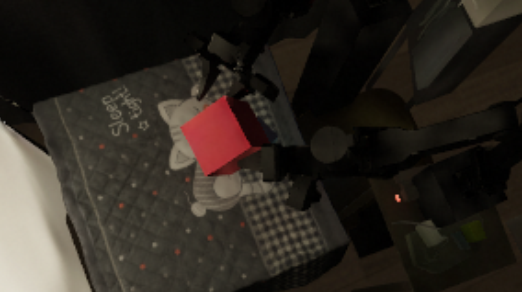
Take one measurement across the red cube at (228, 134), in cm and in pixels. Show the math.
Real size ≈ 13.5 cm
Edge pixels: (193, 154), (257, 118)
Size in pixels = √((257 − 193)² + (154 − 118)²) = 73 px
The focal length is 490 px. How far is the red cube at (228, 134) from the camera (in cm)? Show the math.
Depth = focal length × real size ÷ size in pixels = 490 × 13.5 ÷ 73 = 90.6 cm
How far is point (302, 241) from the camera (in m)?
1.015
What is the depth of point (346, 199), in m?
1.644
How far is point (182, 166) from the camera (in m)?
1.006
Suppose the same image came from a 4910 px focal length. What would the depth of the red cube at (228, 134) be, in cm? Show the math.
Depth = focal length × real size ÷ size in pixels = 4910 × 13.5 ÷ 73 = 908.0 cm
